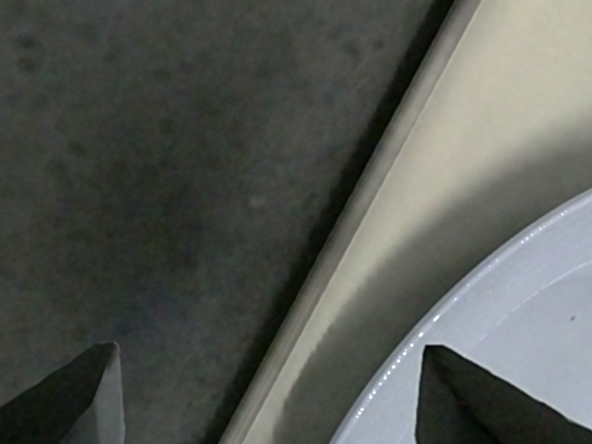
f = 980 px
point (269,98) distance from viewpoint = 0.238m
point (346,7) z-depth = 0.237m
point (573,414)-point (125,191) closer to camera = point (125,191)
